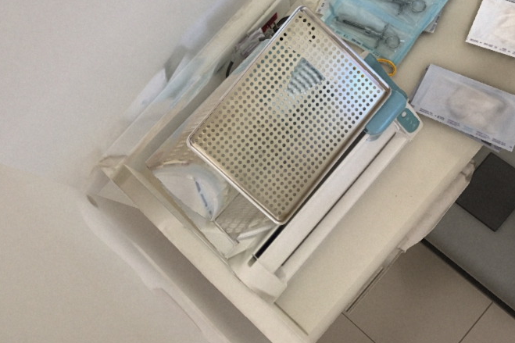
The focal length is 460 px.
The 3D distance between the blue pouch at column 385, row 30 and the white gauze pouch at column 492, row 112 comes to 24.7 centimetres.
Side to side, the width of the perforated metal tray at column 223, row 101 is about 30.6 centimetres.
